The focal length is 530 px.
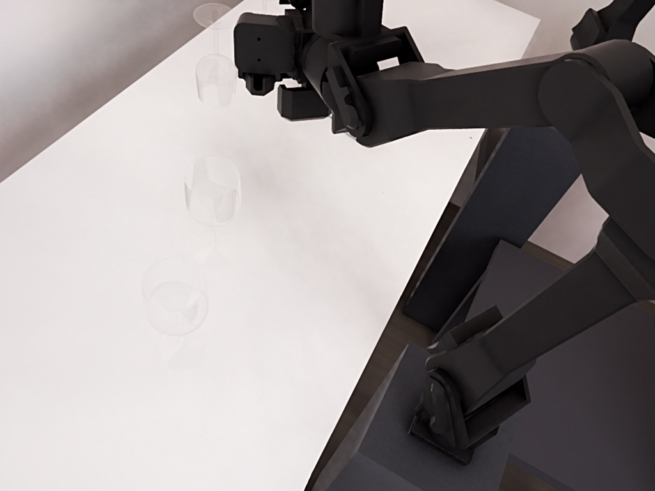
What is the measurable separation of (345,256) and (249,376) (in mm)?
193

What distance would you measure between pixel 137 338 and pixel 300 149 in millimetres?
343

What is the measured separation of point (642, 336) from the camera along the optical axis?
3.254ft

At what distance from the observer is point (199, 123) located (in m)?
0.75

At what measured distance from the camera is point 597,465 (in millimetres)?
836

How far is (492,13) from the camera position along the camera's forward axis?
104.4 centimetres

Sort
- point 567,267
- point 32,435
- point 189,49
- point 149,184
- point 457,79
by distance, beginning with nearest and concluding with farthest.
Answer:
point 457,79
point 32,435
point 149,184
point 189,49
point 567,267

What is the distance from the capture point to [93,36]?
92.1 centimetres

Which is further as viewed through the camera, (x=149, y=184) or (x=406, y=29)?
(x=149, y=184)

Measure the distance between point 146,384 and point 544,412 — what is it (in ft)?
2.14

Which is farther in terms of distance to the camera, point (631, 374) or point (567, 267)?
point (567, 267)

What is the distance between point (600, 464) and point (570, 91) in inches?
30.46

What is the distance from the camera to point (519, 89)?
30.1 cm

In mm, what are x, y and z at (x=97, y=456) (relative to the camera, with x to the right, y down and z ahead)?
(-210, 193, 486)

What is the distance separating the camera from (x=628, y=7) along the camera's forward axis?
0.74 meters

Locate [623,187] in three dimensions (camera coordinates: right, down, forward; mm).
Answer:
(136, -27, 245)

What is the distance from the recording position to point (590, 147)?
0.26 meters
